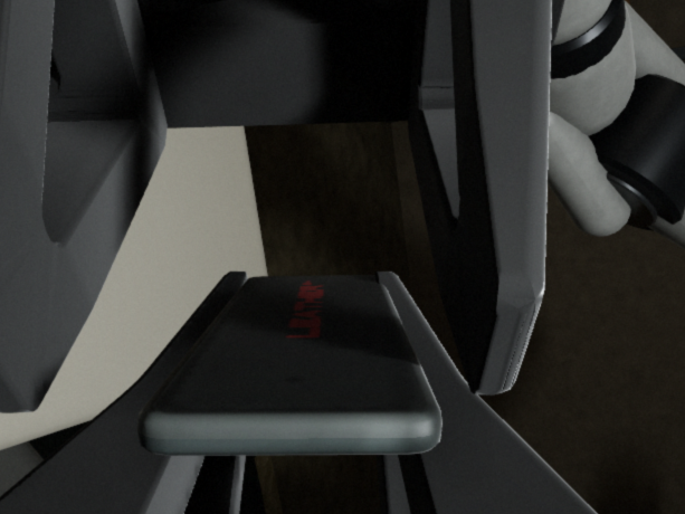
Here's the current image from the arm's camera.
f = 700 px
What's farther from the viewpoint: the leather tag at [275, 380] or point [640, 183]?
=> point [640, 183]
From this vantage point, how far off is point [627, 131] in centimetres? Just the number.
=> 40
Please compute the straight-line distance between point [170, 54] and the leather tag at [275, 380]. I need it in centimetres. Just the number.
=> 8
